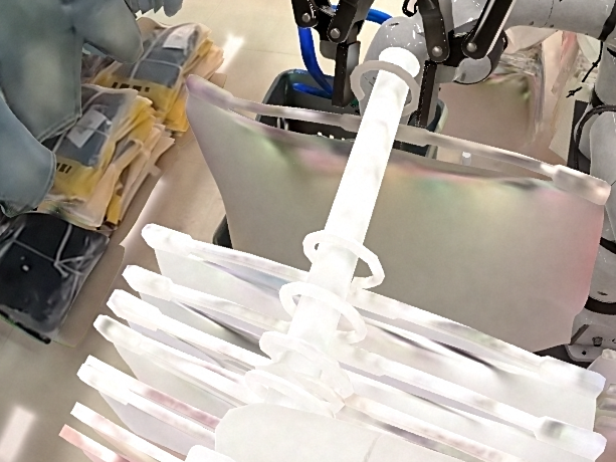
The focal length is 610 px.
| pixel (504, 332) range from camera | 0.6 m |
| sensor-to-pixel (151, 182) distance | 2.0 m |
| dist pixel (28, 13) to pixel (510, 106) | 1.2 m |
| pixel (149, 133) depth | 1.9 m |
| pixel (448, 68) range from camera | 0.3 m |
